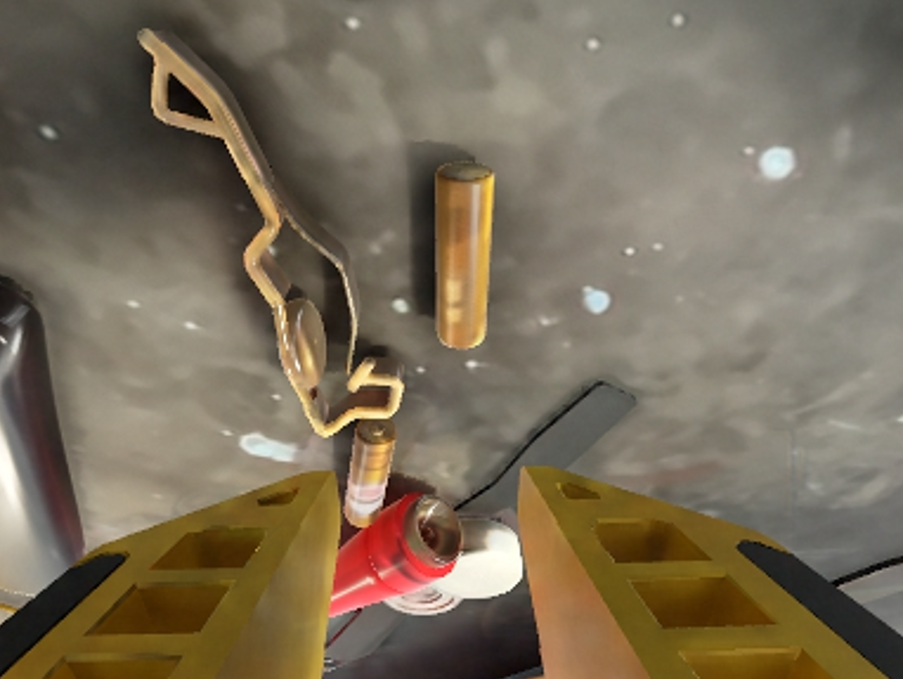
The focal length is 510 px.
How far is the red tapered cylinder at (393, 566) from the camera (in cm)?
18.1
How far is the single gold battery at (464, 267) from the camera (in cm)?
13.6
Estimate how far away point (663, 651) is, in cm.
4.6
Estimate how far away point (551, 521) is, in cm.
7.2
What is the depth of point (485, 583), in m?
0.212
